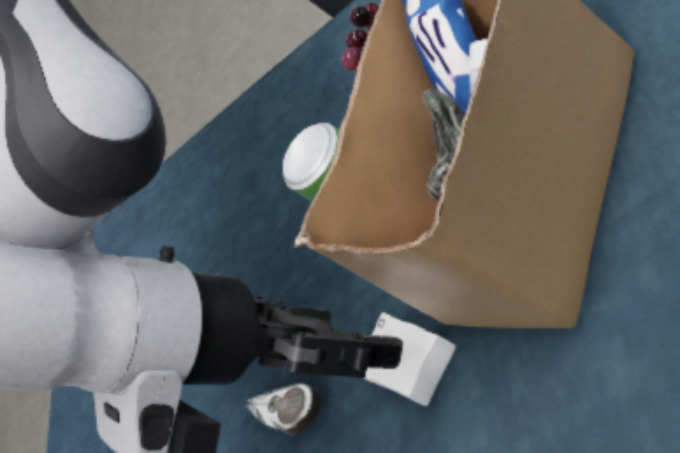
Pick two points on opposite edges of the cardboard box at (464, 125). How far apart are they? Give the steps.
Physical size ≈ 19.8 cm
Endpoints: (353, 86), (607, 175)
Apparent size = sqrt((607 - 353)^2 + (175 - 86)^2) = 269 px
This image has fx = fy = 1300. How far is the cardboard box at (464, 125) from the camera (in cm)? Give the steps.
Distance from the camera = focal length * physical size / apparent size = 1300 * 19.8 / 269 = 95.7 cm
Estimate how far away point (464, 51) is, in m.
0.978
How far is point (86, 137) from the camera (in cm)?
75.3
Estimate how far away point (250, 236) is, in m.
1.251
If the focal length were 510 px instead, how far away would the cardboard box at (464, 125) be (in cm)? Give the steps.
Distance from the camera = focal length * physical size / apparent size = 510 * 19.8 / 269 = 37.5 cm
